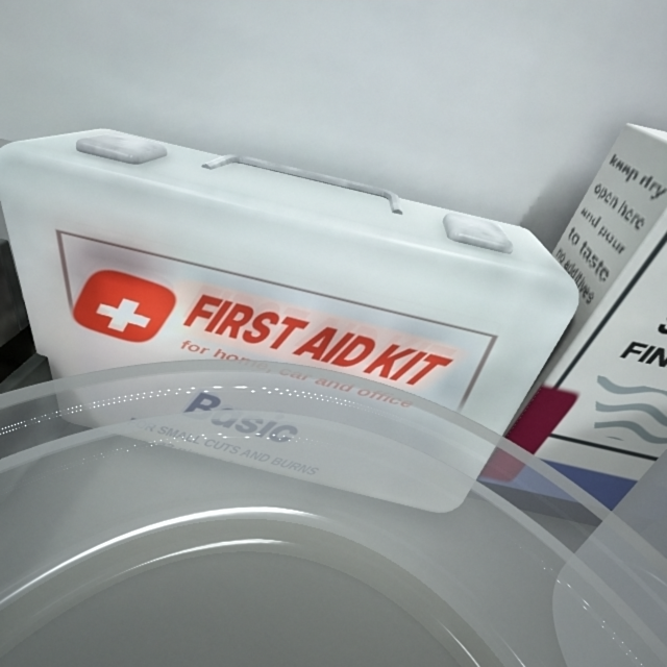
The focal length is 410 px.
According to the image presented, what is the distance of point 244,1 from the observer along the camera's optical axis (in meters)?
0.166

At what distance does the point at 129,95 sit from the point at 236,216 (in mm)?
118

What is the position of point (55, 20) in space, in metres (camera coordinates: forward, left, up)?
(0.182, 0.123, 0.138)

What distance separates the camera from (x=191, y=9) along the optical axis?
17.1 cm

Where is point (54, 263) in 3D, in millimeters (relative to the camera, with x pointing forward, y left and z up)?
(151, 102, 26)

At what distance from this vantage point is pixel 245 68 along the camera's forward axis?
180 mm

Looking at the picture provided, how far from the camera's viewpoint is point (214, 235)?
137mm

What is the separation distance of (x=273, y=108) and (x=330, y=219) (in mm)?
92

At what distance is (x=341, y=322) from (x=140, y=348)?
0.275 ft

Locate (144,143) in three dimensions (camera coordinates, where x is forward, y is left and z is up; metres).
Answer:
(0.147, 0.068, 0.068)

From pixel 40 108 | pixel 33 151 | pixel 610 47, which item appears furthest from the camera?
pixel 40 108

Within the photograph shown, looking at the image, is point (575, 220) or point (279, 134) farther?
point (279, 134)

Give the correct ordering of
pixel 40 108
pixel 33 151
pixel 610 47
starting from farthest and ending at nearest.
pixel 40 108, pixel 610 47, pixel 33 151

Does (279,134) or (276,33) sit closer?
(276,33)

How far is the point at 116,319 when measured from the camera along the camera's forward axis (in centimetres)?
16.0

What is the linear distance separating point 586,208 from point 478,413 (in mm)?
89

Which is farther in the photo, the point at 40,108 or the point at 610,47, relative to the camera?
the point at 40,108

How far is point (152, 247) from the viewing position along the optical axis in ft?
0.466

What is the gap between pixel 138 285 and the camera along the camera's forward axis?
0.151 metres

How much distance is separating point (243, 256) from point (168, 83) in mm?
112

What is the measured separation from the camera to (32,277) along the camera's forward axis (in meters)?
0.155

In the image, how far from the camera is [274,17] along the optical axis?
16.8cm

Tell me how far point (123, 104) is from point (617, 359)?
0.242 m
